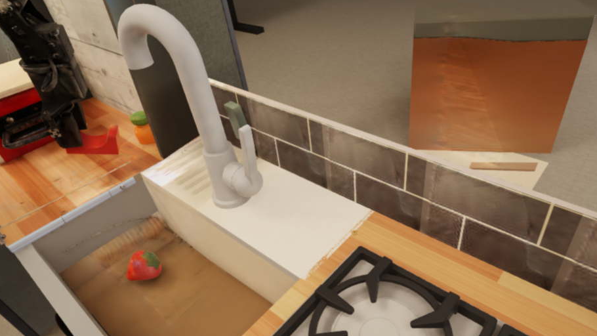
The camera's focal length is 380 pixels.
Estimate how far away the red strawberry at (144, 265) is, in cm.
50.7
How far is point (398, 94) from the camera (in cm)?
183.0
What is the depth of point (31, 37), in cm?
39.7
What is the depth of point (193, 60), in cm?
36.0
